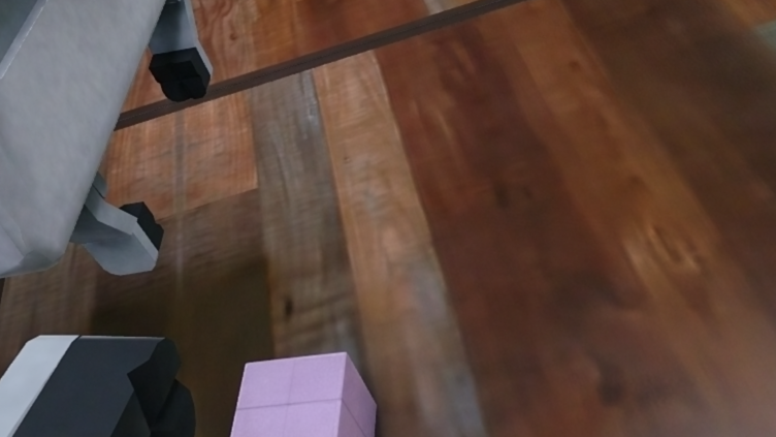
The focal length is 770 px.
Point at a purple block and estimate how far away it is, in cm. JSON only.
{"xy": [330, 432], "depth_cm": 32.7}
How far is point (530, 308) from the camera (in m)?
0.41
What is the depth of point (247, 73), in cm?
60.3
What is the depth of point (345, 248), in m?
0.46
